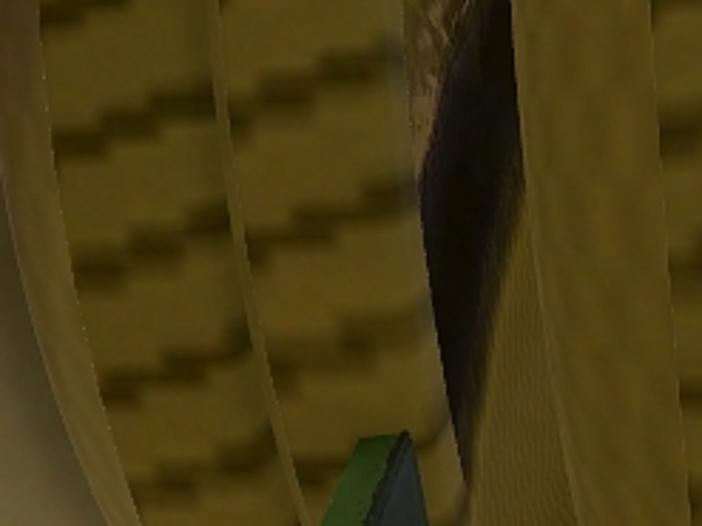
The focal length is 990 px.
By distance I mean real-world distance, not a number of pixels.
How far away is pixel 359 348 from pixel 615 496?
5.2 centimetres

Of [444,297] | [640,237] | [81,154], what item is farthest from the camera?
[444,297]

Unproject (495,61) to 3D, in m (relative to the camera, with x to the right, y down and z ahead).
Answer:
(0.053, -0.075, 0.364)

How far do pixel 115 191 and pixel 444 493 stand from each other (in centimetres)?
6.7

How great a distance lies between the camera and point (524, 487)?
0.385m

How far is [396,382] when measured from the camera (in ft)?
0.488

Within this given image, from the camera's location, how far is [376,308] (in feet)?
0.478

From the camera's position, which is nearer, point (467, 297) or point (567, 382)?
point (567, 382)

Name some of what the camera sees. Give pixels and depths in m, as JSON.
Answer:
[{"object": "woven tray", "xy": [652, 61], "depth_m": 0.128}]

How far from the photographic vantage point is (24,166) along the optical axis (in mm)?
178

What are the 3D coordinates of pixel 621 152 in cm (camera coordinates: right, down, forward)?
(3.8, -1.6, 13.6)

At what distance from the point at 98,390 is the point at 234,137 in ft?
0.175

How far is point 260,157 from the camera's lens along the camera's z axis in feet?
0.482

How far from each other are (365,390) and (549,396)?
0.945 ft

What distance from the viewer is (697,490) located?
0.460 ft

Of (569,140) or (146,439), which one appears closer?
(569,140)

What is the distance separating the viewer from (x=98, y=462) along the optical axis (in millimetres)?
192

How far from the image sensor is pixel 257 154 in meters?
0.147
